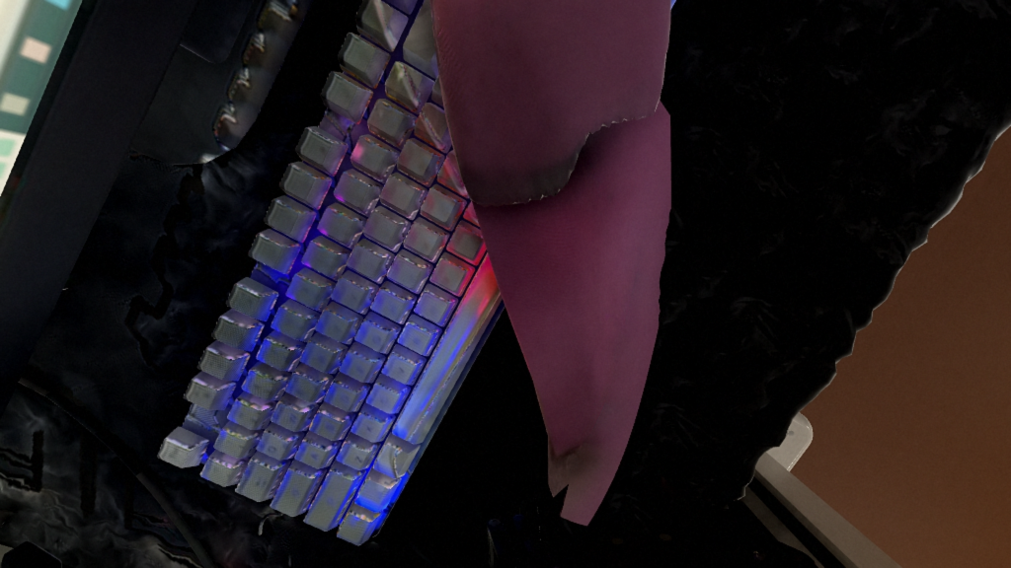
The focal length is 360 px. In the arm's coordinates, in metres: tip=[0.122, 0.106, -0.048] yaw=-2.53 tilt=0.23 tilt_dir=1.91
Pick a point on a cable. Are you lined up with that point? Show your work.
Cable: at (25, 380)
Going straight down, the gripper lands at: (591, 471)
Error right in the image ≈ -0.339 m
Error up in the image ≈ 0.058 m
Image right, in the arm's axes = (cos(yaw), sin(yaw)) = (cos(-2.53), sin(-2.53)) = (-0.819, -0.574)
Image up, in the arm's axes = (-sin(yaw), cos(yaw)) = (0.574, -0.819)
Move = error right · image right + error up · image up = -0.339 · (-0.819, -0.574) + 0.058 · (0.574, -0.819) = (0.311, 0.147) m
Goal = tip + move = (0.122, 0.106) + (0.311, 0.147) = (0.433, 0.253) m
Distance to move = √(0.311² + 0.147²) = 0.344 m
Lined up (within 0.02 m)? 0.344 ≥ 0.02, so no
